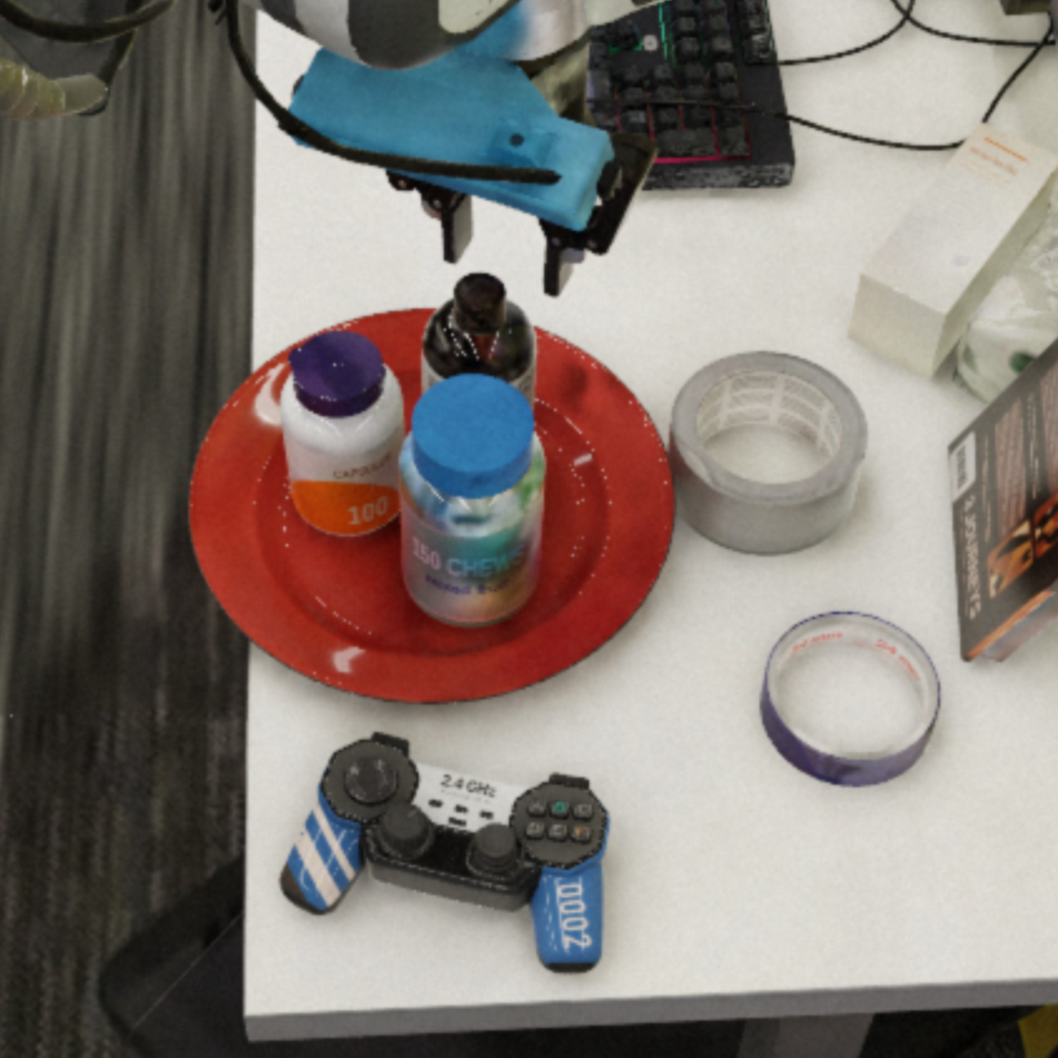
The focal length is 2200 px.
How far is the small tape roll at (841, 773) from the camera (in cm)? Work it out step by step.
Physical size ≈ 8.5 cm
Edges: (764, 677), (935, 720)
Size in the image = sqrt((935 - 764)^2 + (720 - 677)^2) = 176 px
Depth = focal length * physical size / size in the image = 2200 * 8.5 / 176 = 106.2 cm
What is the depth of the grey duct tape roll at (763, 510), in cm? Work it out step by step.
Physical size ≈ 11.2 cm
Edges: (748, 553), (781, 353)
Size in the image = sqrt((781 - 748)^2 + (553 - 353)^2) = 203 px
Depth = focal length * physical size / size in the image = 2200 * 11.2 / 203 = 121.4 cm
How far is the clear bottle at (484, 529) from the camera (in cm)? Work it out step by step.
Physical size ≈ 7.0 cm
Edges: (401, 528), (541, 531)
Size in the image = sqrt((541 - 401)^2 + (531 - 528)^2) = 140 px
Depth = focal length * physical size / size in the image = 2200 * 7.0 / 140 = 110.0 cm
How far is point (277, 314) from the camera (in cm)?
128.2
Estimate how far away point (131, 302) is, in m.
2.258
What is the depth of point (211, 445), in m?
1.196
